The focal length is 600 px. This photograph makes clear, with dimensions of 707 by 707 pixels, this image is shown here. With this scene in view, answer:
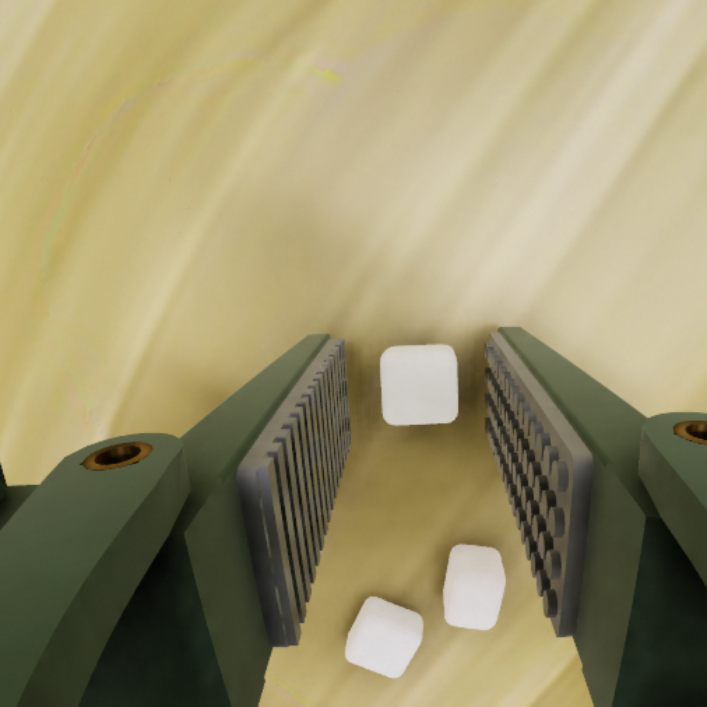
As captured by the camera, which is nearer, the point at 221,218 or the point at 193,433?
the point at 193,433

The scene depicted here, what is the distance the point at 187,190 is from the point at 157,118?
0.069 feet

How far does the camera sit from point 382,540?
0.469ft

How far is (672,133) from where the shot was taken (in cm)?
12.2

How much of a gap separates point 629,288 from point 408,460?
6.6 centimetres

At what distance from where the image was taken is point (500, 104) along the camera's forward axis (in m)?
0.126

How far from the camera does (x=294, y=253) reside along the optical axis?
135 millimetres

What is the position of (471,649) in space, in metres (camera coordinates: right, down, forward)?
(0.031, 0.080, 0.145)

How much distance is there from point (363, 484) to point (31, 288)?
0.102 meters

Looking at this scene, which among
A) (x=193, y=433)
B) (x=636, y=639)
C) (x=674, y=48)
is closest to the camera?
(x=636, y=639)

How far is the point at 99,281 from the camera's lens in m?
0.141

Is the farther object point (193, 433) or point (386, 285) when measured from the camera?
point (386, 285)

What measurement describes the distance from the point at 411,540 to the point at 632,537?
10.7 cm

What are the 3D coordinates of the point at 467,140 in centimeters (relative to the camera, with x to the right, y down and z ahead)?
(2.4, -4.9, 12.8)

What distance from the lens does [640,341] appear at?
12.9 cm

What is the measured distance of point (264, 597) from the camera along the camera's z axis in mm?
57

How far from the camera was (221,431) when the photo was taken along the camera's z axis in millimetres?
64
